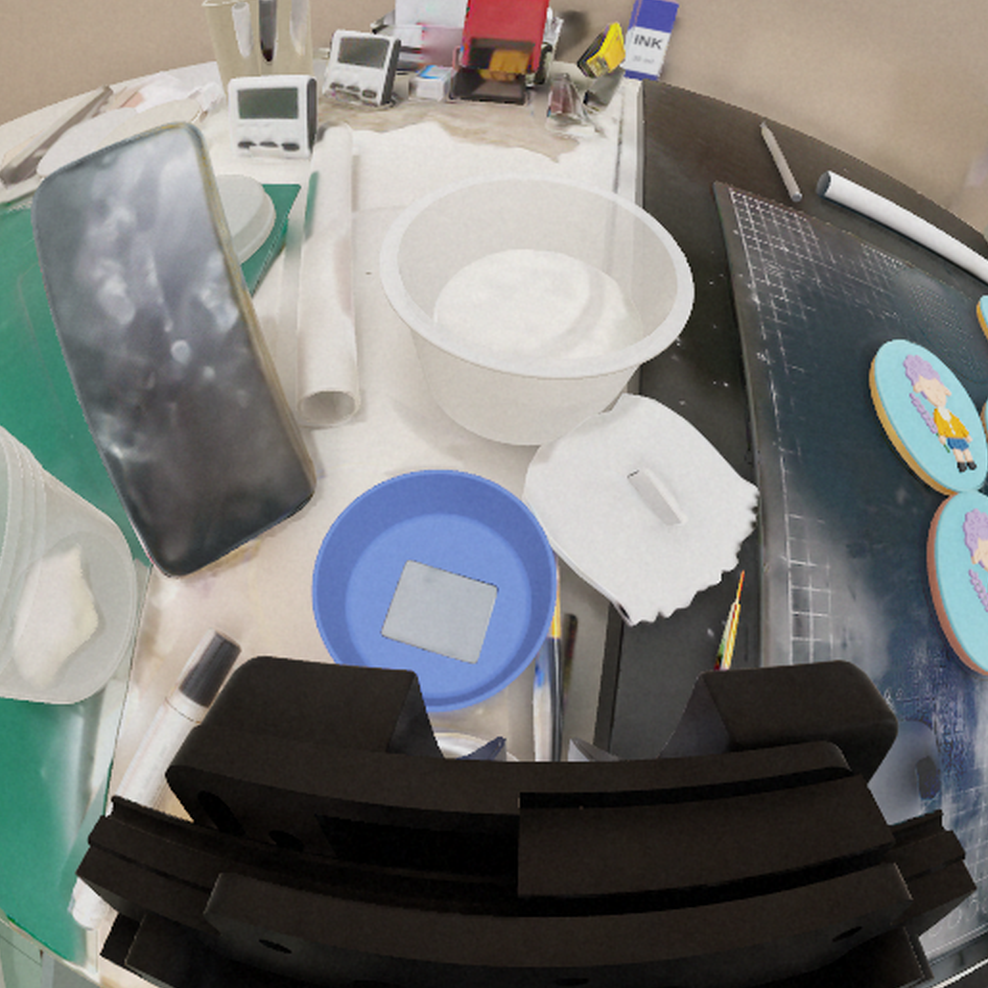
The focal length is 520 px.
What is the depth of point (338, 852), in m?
0.04
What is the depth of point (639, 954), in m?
0.02
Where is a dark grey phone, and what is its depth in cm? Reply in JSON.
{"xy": [148, 298], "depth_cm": 13.7}
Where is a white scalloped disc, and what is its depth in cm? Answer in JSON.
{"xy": [639, 518], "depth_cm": 18.3}
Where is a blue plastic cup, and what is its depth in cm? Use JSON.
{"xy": [369, 528], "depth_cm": 18.1}
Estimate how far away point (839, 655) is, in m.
0.18
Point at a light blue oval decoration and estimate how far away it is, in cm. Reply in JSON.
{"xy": [914, 401], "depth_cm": 22.4}
